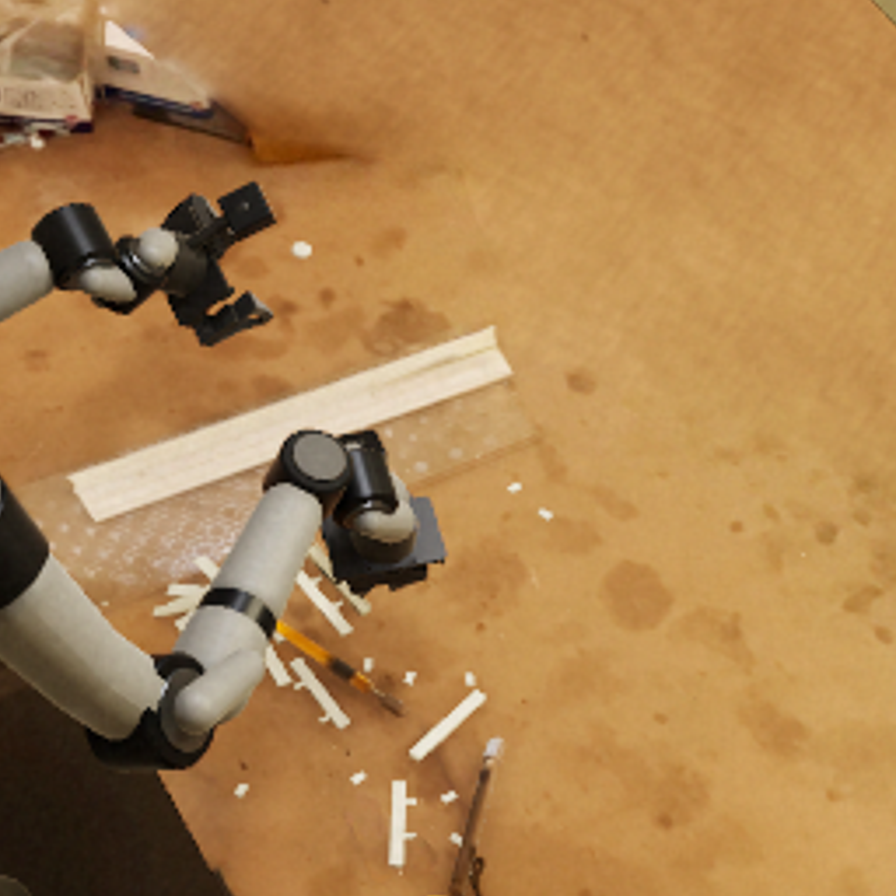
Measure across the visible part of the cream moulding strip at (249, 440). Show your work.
Physical span ≈ 45.1 cm
Opposite edges: (80, 499), (500, 353)
Span in pixels = √((500 − 80)² + (499 − 353)²) = 445 px
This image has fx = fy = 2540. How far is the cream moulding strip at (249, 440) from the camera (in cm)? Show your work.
Depth = focal length × physical span ÷ span in pixels = 2540 × 45.1 ÷ 445 = 257.4 cm
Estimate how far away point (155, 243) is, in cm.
229.7
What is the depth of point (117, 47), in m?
2.83
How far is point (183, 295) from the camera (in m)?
2.40
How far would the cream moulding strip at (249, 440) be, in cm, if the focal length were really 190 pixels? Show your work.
Depth = focal length × physical span ÷ span in pixels = 190 × 45.1 ÷ 445 = 19.3 cm
